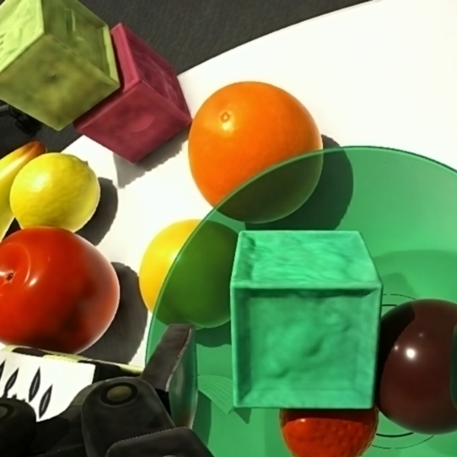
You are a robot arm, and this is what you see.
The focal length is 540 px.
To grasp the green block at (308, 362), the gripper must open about 53 mm.
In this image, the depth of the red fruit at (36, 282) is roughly 284 mm.
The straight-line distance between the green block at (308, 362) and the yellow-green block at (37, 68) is 223 mm.
